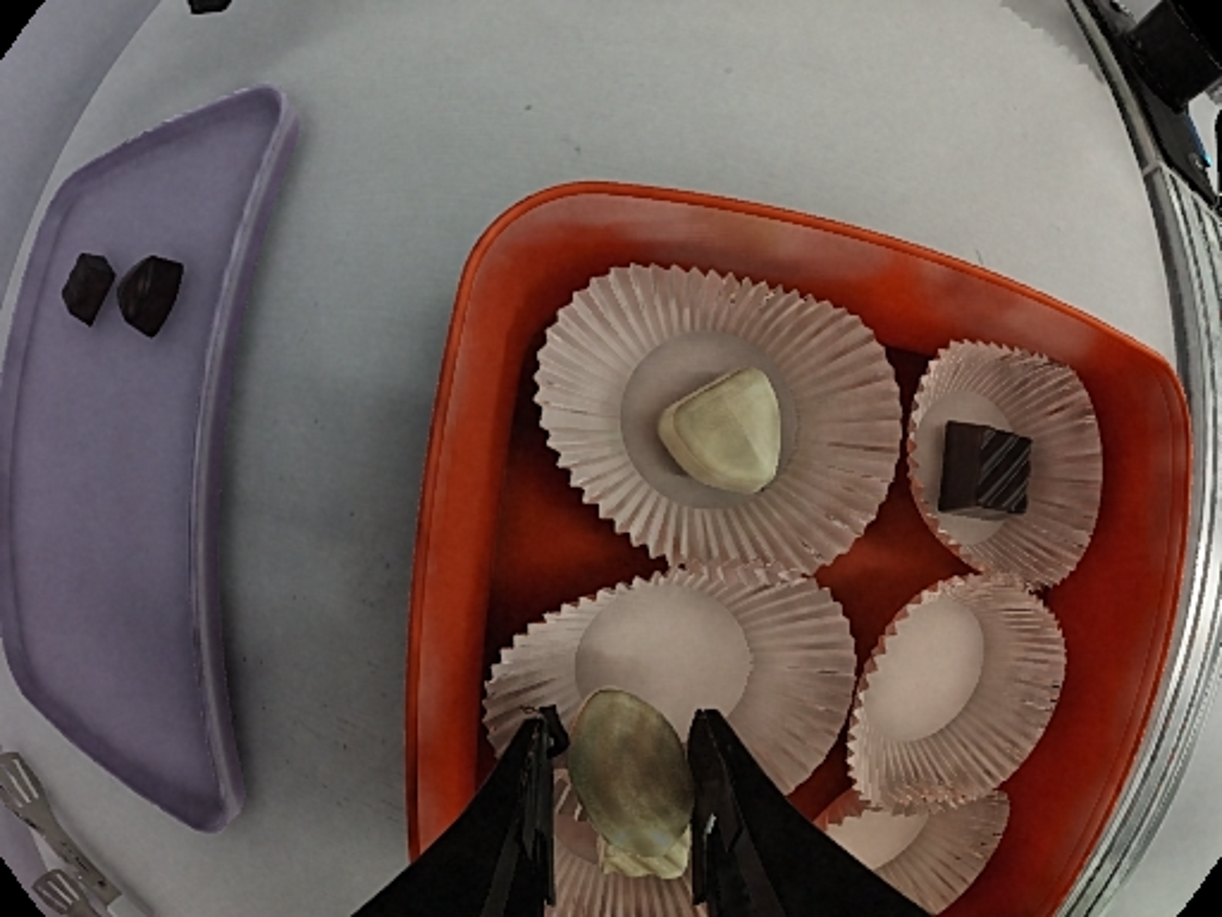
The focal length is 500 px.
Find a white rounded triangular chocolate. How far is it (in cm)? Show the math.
Location: (741, 419)
Endpoints: (702, 387), (760, 489)
Span in the image = sqrt((760 - 702)**2 + (489 - 387)**2) = 117 px
Actual span ~ 2.7 cm
Distance from the camera = focal length * actual span / span in the image = 500 * 2.7 / 117 = 11.5 cm
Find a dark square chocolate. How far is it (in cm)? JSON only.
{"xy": [970, 481], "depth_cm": 11.3}
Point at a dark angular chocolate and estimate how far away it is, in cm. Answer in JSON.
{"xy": [84, 290], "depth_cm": 12.5}
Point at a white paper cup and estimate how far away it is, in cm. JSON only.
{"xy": [963, 712], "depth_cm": 12.1}
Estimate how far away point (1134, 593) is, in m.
0.08
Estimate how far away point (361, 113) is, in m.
0.14
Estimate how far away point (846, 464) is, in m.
0.12
